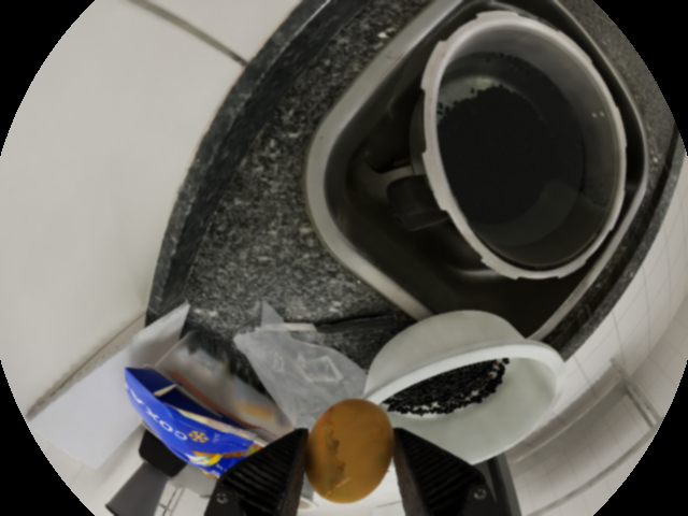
As the crow flies, the large round pot at pixel (488, 167) to the surface at (428, 76) is 6.0 inches.
The brown potato at pixel (360, 450) and the black handled knife at pixel (340, 323) are 7.1 inches apart.
The camera sees the large round pot at pixel (488, 167) at a depth of 10.5 inches.
Of the translucent white plastic tub at pixel (217, 383) and the brown potato at pixel (360, 450), the shallower in depth is the brown potato.
The black handled knife at pixel (340, 323) is at a depth of 10.2 inches.
The surface at (120, 362) lies at roughly 7.0 inches from the camera.
Between the surface at (586, 237) and the surface at (135, 373), the one closer to the camera is the surface at (135, 373).
